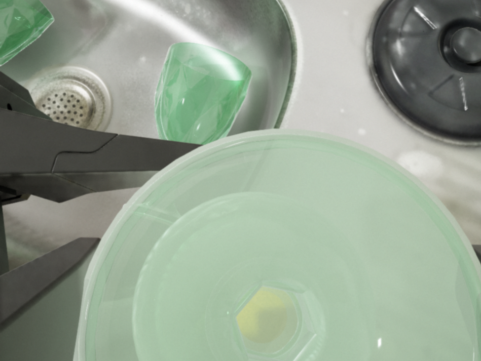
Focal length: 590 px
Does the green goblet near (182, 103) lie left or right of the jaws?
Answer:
left
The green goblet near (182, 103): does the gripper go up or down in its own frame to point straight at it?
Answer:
down
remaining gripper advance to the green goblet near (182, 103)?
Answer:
approximately 39.0 centimetres
